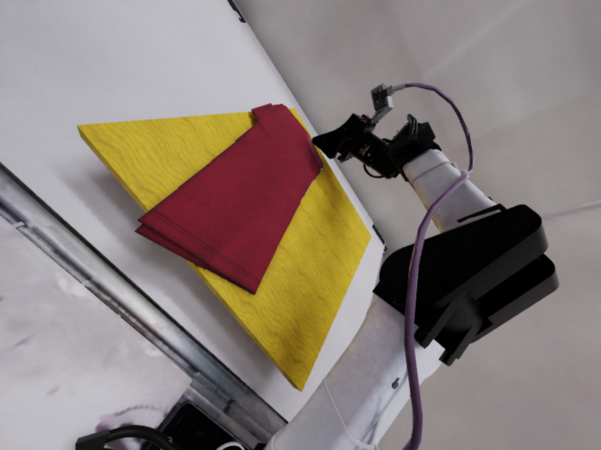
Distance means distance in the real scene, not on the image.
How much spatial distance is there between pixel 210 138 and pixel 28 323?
11.60 inches

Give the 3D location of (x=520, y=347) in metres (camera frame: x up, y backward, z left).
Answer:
(-0.246, -0.357, -0.443)

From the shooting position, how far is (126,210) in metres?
0.26

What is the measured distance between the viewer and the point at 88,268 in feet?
0.76

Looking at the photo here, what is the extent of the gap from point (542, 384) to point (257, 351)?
1.642 ft

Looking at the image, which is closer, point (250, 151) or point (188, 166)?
point (188, 166)

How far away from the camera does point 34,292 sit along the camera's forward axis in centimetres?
18.9

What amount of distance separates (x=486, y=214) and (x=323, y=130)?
2.100 feet

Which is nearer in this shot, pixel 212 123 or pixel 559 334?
pixel 212 123

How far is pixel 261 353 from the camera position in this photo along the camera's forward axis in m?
0.33

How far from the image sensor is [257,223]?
290 millimetres

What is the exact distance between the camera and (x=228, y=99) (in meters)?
0.46

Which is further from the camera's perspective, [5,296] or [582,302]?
[582,302]

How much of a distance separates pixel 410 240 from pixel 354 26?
2.478 feet

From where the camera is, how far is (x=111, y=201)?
0.834ft

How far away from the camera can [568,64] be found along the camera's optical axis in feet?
1.26

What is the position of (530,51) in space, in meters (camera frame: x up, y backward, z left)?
(0.389, -0.397, -0.513)
